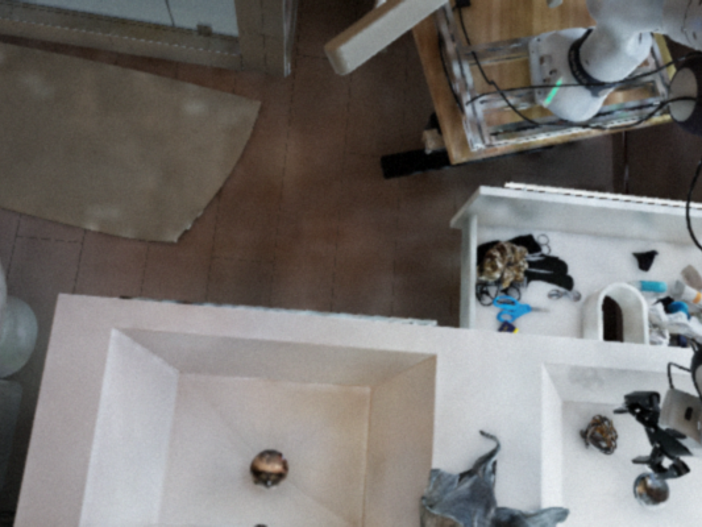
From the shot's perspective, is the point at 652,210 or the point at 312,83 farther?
the point at 312,83

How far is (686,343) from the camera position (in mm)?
1355

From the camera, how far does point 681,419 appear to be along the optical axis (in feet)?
2.965

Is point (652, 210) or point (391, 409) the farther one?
point (652, 210)

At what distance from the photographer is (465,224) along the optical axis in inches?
54.45

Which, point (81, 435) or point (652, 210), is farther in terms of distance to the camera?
point (652, 210)

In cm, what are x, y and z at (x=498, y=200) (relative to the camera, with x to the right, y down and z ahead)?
(30.8, -13.1, 126.0)

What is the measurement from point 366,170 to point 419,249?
327mm

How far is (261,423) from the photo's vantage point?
114.0cm

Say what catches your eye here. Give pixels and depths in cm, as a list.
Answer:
- open drawer (502, 216): 135.3 cm
- blue scissors (524, 310): 136.9 cm
- bath mat (42, 108): 201.1 cm
- brown patterned scrunchie (510, 254): 134.6 cm
- black comb (556, 268): 140.4 cm

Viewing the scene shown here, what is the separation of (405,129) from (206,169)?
694mm

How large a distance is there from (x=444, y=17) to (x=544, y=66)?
0.250 metres

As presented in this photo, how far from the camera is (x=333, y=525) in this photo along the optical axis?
1107mm

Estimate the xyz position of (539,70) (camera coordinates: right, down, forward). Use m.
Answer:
(0.424, -0.434, 1.353)

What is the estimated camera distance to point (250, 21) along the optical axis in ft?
6.027

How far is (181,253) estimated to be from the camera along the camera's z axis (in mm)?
1959

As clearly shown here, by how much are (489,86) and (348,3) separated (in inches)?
41.55

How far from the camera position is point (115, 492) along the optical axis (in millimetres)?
1015
